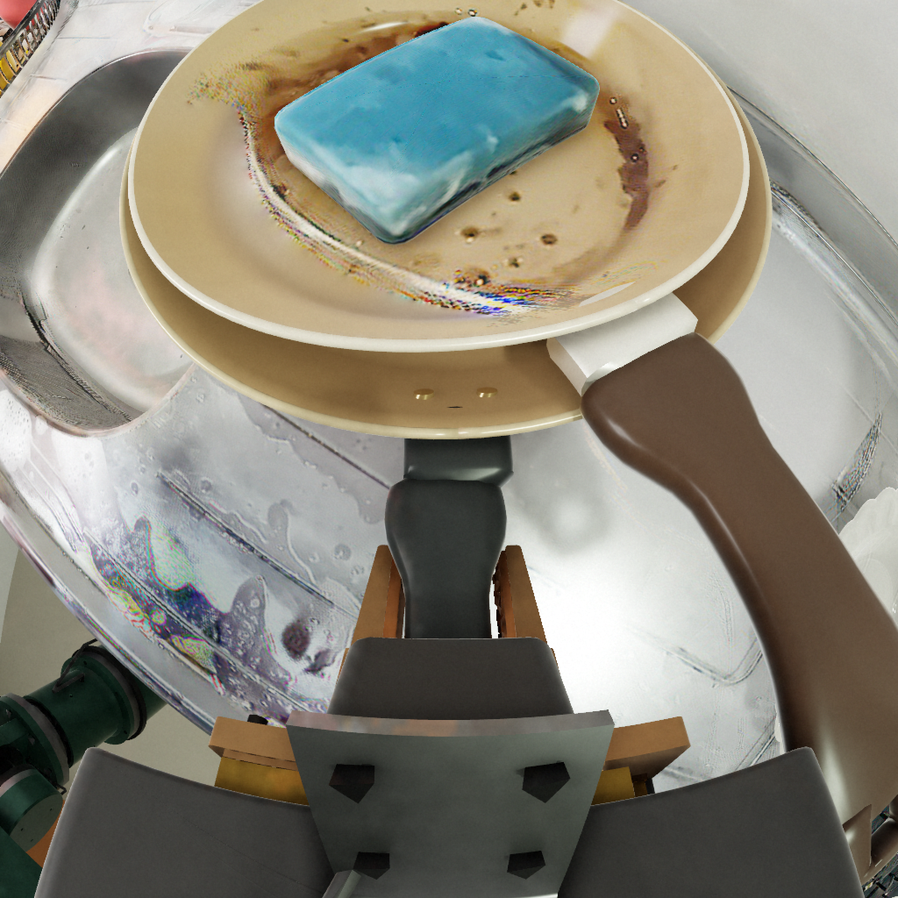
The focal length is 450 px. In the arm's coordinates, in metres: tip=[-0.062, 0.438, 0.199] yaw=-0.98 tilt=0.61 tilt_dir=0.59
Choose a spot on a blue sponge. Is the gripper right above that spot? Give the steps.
Blue sponge: pixel (381, 150)
Going straight down, the gripper lands at: (448, 521)
Offset right in the picture ≈ -0.021 m
Offset up in the picture ≈ 0.125 m
Picture right, in the arm's axes = (cos(yaw), sin(yaw)) = (cos(-0.98), sin(-0.98)) = (0.557, -0.830)
Picture up, in the arm's axes = (-sin(yaw), cos(yaw)) = (0.830, 0.557)
Move = offset right * picture right + offset up * picture up = -0.021 * (0.557, -0.830) + 0.125 * (0.830, 0.557) = (0.092, 0.087) m
Goal = tip + move = (-0.062, 0.438) + (0.092, 0.087) = (0.030, 0.525) m
Length of the move = sqrt(0.092^2 + 0.087^2) = 0.127 m
Lined up (within 0.02 m)? 0.127 >= 0.02, so no
